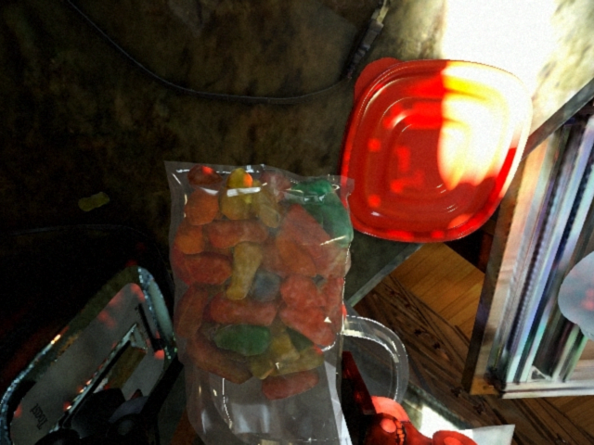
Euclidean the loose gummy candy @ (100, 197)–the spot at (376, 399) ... 10.6 in
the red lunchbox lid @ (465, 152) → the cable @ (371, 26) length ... 5.4 in
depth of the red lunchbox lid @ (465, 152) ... 9.5 in
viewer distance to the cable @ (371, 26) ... 7.3 in
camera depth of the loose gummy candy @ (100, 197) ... 9.0 in
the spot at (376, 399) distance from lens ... 4.2 in
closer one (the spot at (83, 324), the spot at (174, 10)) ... The spot at (83, 324)
